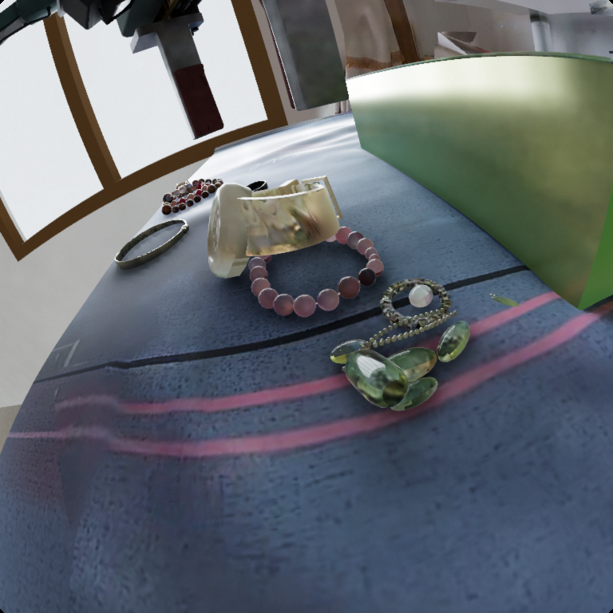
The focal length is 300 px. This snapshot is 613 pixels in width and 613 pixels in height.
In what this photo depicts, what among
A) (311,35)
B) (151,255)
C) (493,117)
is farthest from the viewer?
(151,255)

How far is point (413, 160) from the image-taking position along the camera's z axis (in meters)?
0.17

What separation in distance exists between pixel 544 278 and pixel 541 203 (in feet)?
0.09

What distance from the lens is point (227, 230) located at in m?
0.10

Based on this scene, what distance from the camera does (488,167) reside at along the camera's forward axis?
9.4 centimetres

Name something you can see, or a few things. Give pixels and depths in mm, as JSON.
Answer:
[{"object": "green stone jewellery", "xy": [394, 371], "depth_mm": 57}, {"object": "pink bead bracelet", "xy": [258, 262], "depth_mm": 122}, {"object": "brown bead bracelet", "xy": [210, 189], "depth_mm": 268}, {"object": "cream wristwatch", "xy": [270, 230], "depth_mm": 105}, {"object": "thin metal bangle", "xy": [155, 254], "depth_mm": 176}]

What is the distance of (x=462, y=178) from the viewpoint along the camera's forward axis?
118 mm

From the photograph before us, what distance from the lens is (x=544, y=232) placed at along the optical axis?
7.5cm

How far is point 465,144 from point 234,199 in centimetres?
10.2

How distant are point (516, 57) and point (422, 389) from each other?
0.335 feet

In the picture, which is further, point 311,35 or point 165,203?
point 165,203

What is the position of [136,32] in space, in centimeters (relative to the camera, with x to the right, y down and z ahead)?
(-8.5, -13.7, 8.5)

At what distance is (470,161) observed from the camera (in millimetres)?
105

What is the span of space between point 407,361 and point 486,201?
87mm

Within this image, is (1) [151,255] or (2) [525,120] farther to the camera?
(1) [151,255]

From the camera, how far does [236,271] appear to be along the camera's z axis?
0.403 ft

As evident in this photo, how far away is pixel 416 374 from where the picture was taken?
0.220 ft

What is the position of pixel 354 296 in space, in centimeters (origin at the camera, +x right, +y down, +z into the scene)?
(1.6, -0.3, 9.8)
